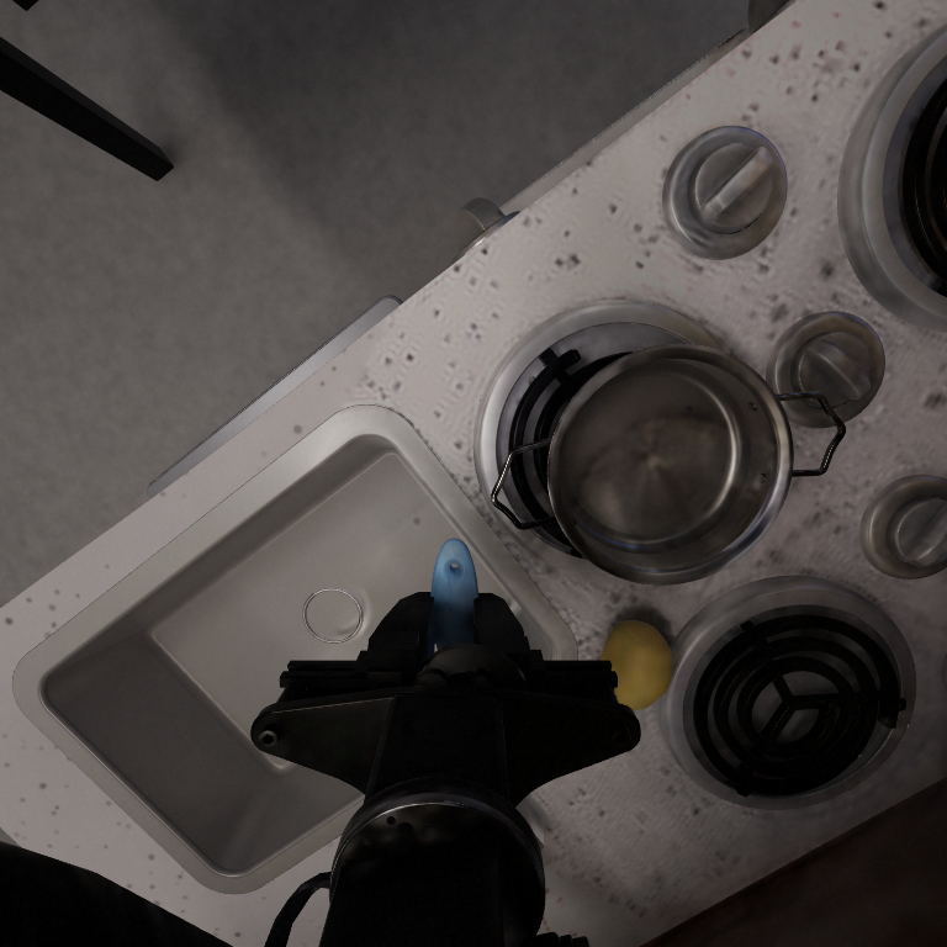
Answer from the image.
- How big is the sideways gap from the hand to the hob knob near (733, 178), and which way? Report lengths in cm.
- For the hob knob near (733, 178): 11 cm right.
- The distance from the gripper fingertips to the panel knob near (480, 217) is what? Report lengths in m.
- About 0.20 m from the panel knob near (480, 217).
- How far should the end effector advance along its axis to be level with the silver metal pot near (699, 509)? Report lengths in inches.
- 2 in or so.
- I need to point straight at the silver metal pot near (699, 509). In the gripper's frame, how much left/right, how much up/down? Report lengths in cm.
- The gripper should go 11 cm right and 3 cm up.
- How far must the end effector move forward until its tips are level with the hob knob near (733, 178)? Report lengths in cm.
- The hob knob near (733, 178) is 4 cm ahead.
